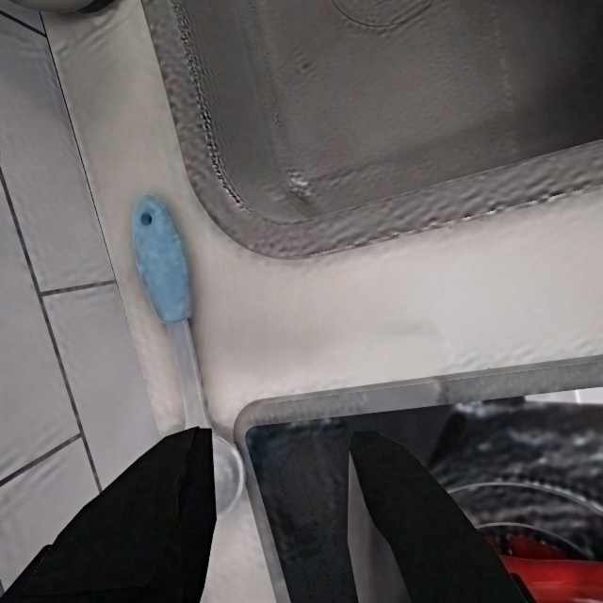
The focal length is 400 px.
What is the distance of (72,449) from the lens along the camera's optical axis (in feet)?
0.442

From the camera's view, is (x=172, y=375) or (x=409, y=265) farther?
(x=172, y=375)

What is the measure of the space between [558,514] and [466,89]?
17.2 centimetres

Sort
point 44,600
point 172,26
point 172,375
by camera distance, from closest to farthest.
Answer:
point 44,600
point 172,26
point 172,375

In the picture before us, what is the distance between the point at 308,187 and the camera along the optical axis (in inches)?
8.14

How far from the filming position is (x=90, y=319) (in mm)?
152

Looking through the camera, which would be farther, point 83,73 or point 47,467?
point 83,73

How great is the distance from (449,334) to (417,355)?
0.013 metres

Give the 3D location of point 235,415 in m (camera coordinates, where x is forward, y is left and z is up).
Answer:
(0.163, 0.027, -0.046)

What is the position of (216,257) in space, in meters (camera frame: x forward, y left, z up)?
(0.154, 0.033, 0.017)

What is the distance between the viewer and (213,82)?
0.153 meters

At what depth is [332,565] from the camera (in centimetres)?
15.7

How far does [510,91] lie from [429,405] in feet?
0.466

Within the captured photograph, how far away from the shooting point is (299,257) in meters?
0.141

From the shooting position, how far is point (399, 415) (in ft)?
0.458

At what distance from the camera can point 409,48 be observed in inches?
7.27

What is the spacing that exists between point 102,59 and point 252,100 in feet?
0.208

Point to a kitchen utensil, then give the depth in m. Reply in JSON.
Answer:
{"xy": [163, 265], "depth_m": 0.151}
